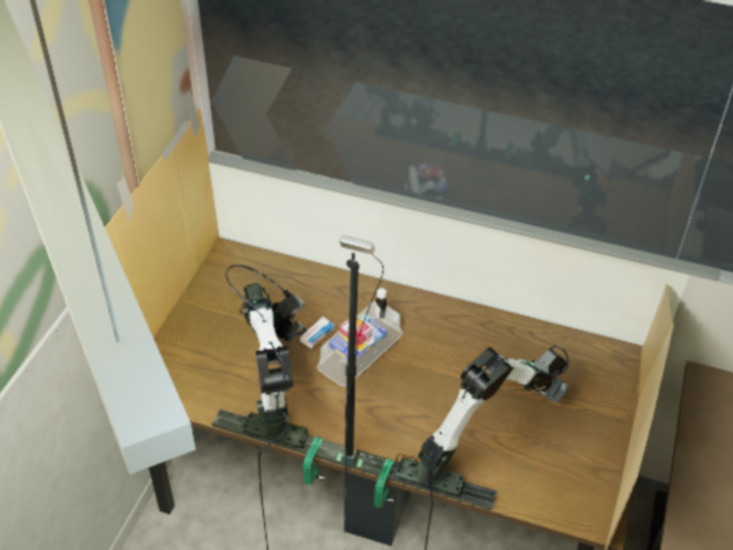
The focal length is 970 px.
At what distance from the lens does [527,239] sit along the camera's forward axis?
3186 millimetres

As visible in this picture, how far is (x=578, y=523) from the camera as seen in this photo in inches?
112.36

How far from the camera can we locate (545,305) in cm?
336.6

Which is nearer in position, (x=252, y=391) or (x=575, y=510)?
(x=575, y=510)

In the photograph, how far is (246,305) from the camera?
9.351 ft

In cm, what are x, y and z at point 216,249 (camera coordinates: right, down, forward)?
(-56.0, -9.5, 363.6)

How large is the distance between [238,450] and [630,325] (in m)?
1.62

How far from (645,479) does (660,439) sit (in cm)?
26.1

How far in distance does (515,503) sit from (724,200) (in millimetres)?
1100

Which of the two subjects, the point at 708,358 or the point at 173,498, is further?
the point at 173,498

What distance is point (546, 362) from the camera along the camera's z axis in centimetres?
294.9

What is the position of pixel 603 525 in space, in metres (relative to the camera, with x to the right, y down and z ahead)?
(0.697, 0.740, 2.849)

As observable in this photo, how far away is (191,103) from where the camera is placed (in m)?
3.19

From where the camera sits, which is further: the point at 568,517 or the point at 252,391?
the point at 252,391

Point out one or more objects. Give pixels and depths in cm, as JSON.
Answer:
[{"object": "white box", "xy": [315, 334], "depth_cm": 331.3}]

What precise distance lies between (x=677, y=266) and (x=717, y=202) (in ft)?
0.87

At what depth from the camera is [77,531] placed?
10.521ft

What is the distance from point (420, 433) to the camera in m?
3.07
